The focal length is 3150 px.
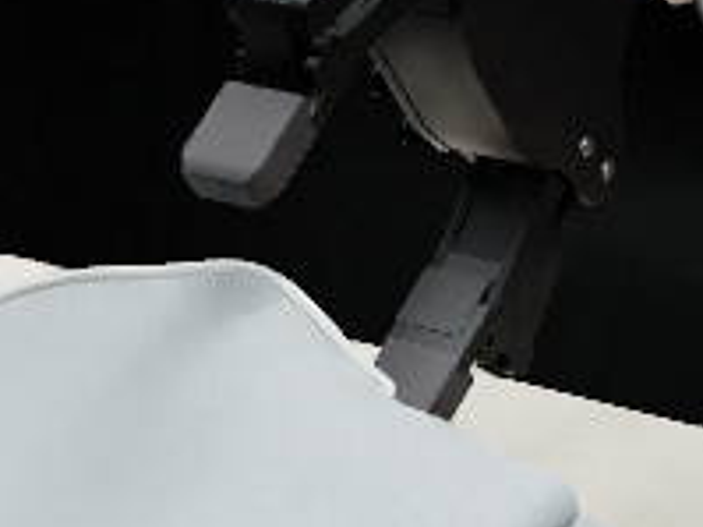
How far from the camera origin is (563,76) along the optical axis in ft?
1.989

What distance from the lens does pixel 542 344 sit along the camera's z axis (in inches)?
88.45

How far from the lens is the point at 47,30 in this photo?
2407 mm

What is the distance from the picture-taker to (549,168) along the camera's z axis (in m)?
0.608

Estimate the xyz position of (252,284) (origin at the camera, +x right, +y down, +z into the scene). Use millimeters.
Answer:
(-18, 4, 569)

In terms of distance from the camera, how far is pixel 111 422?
557 millimetres

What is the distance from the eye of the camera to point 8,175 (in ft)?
8.120

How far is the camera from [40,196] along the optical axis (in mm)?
2465

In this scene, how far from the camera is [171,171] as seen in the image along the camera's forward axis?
239.0cm

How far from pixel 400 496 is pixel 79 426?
82 millimetres

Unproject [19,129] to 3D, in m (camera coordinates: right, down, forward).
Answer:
(-0.255, -0.104, 2.452)

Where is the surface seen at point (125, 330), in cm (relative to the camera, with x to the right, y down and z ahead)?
(-4.2, 1.2, 58.5)

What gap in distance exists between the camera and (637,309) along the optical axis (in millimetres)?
2183
